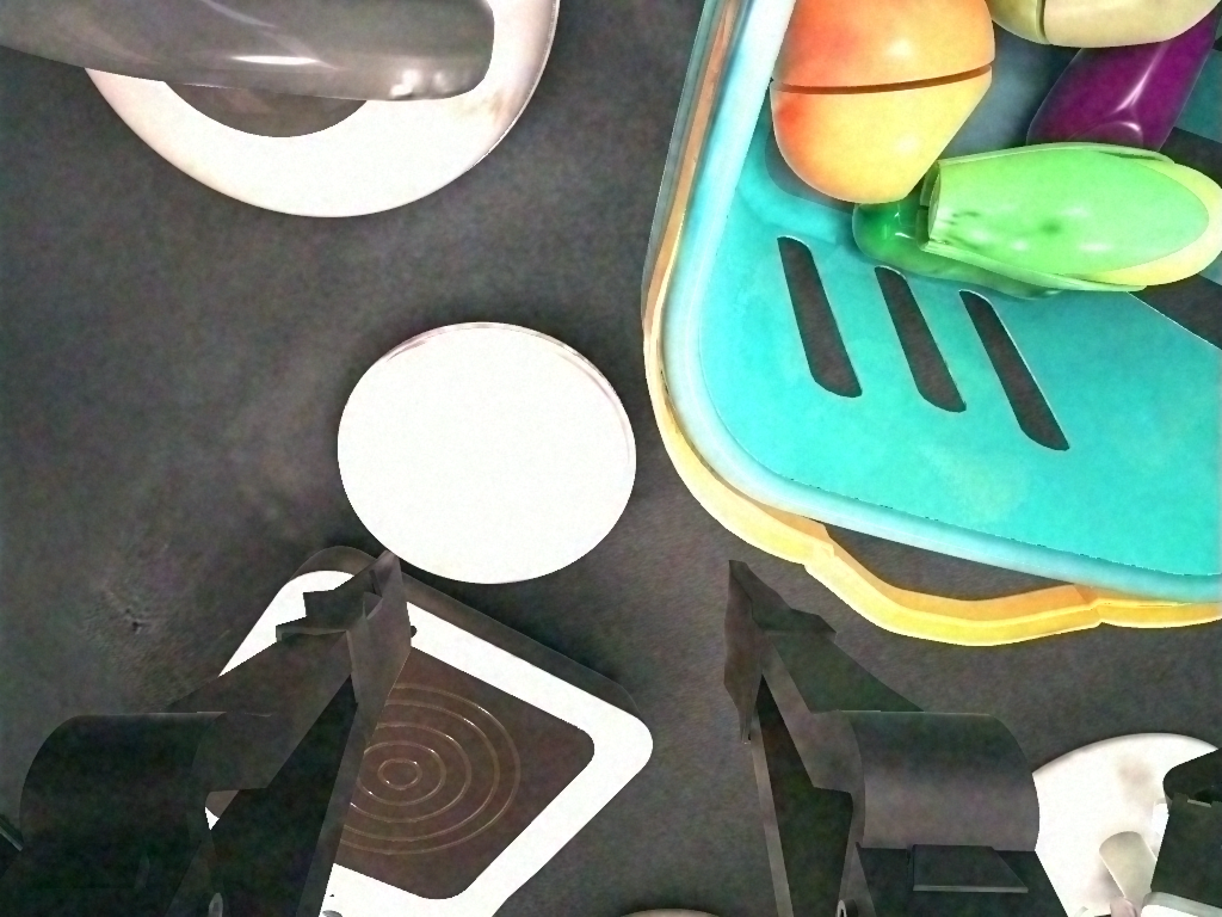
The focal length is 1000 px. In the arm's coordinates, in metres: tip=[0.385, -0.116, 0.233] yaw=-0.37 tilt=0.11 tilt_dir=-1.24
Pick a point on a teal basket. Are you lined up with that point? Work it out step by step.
Teal basket: at (735, 406)
Spot straight below the gripper: (551, 291)
Error right in the image ~ 0.038 m
Error up in the image ~ 0.018 m (measured parallel to the ground, though from here the point appears below the landing spot)
Image right, in the arm's axes = (cos(yaw), sin(yaw)) = (cos(-0.37), sin(-0.37)) = (0.932, -0.362)
Image up, in the arm's axes = (-sin(yaw), cos(yaw)) = (0.362, 0.932)
Move = error right * image right + error up * image up = 0.038 * (0.932, -0.362) + 0.018 * (0.362, 0.932) = (0.042, 0.003) m
New position = tip + move = (0.385, -0.116) + (0.042, 0.003) = (0.427, -0.113) m
Distance to move = sqrt(0.042**2 + 0.003**2) = 0.042 m
Lined up (within 0.02 m)? 0.042 >= 0.02, so no
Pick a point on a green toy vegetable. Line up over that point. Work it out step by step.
Green toy vegetable: at (998, 196)
Spot straight below the gripper: (551, 291)
Error right in the image ~ 0.113 m
Error up in the image ~ 0.045 m
Image right, in the arm's axes = (cos(yaw), sin(yaw)) = (cos(-0.37), sin(-0.37)) = (0.932, -0.362)
Image up, in the arm's axes = (-sin(yaw), cos(yaw)) = (0.362, 0.932)
Move = error right * image right + error up * image up = 0.113 * (0.932, -0.362) + 0.045 * (0.362, 0.932) = (0.122, 0.001) m
New position = tip + move = (0.385, -0.116) + (0.122, 0.001) = (0.507, -0.115) m
Distance to move = sqrt(0.122**2 + 0.001**2) = 0.122 m
Already lined up (within 0.02 m)? 0.122 >= 0.02, so no
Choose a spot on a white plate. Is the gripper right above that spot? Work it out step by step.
White plate: at (489, 456)
Spot straight below the gripper: (551, 291)
Error right in the image ~ -0.022 m
Error up in the image ~ -0.056 m
Image right, in the arm's axes = (cos(yaw), sin(yaw)) = (cos(-0.37), sin(-0.37)) = (0.932, -0.362)
Image up, in the arm's axes = (-sin(yaw), cos(yaw)) = (0.362, 0.932)
Move = error right * image right + error up * image up = -0.022 * (0.932, -0.362) + (-0.056) * (0.362, 0.932) = (-0.041, -0.044) m
New position = tip + move = (0.385, -0.116) + (-0.041, -0.044) = (0.344, -0.160) m
Distance to move = sqrt((-0.041)**2 + (-0.044)**2) = 0.060 m
Lined up (within 0.02 m)? 0.060 >= 0.02, so no
